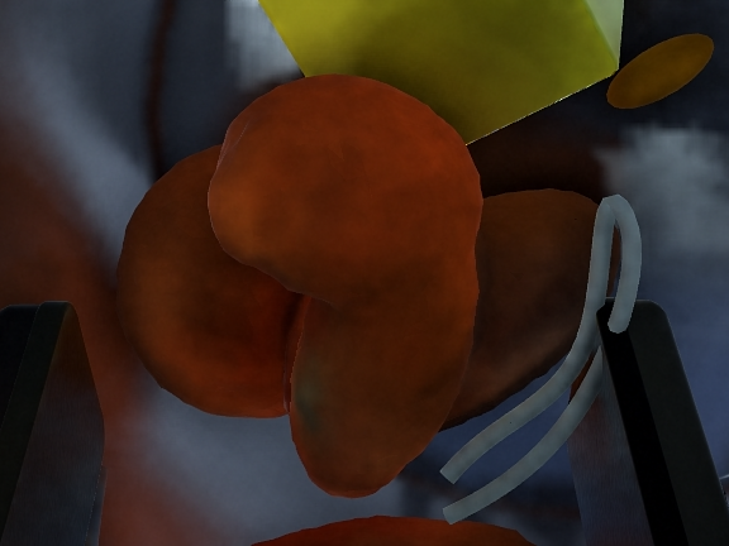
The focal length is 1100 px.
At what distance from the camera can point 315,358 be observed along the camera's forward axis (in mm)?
104

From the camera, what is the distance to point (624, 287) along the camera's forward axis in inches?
3.89

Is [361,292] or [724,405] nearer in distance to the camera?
[361,292]

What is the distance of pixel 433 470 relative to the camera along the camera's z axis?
0.18 meters

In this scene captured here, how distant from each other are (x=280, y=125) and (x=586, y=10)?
3.5cm

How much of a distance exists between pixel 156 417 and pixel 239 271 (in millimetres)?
35

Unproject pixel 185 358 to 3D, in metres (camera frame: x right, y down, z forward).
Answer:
(-0.021, 0.010, 0.132)

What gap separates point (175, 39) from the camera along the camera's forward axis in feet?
0.49

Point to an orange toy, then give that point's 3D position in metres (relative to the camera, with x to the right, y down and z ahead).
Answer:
(300,247), at (-0.005, -0.002, 0.093)

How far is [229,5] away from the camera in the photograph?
0.479 ft

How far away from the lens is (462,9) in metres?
0.11

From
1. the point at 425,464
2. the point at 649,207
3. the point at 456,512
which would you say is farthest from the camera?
the point at 425,464

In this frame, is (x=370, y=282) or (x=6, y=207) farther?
(x=6, y=207)

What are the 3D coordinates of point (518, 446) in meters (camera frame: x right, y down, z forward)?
(0.024, 0.027, 0.170)

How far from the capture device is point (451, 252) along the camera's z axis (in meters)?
0.10

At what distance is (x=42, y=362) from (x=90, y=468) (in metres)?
0.02

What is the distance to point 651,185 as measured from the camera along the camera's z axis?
145 mm

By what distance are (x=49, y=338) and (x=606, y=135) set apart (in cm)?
7.8
